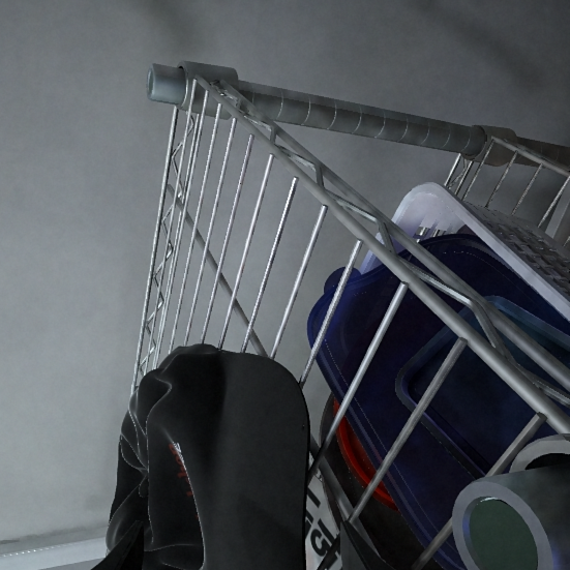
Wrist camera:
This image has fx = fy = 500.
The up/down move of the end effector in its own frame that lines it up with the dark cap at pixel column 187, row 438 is 1.4 cm up.
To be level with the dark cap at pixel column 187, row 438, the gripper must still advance 7.8 cm.
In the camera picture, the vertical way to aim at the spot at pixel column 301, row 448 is up.
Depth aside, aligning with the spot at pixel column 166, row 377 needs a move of 4.3 cm left and 4.2 cm up.
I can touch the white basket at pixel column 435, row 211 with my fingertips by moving 17.4 cm right, 16.1 cm up and 27.6 cm forward.
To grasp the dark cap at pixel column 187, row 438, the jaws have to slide left.
